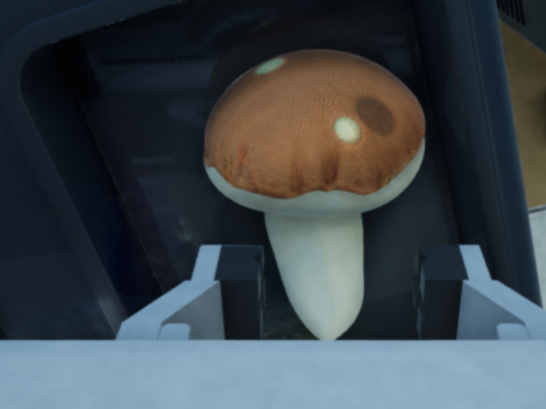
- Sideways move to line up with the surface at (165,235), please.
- Left: 4.8 cm.
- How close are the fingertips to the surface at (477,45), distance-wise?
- 6.1 cm.
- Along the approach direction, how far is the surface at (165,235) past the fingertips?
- 2.9 cm.
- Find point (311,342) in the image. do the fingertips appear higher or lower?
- Higher.
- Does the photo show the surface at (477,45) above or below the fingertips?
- Above.
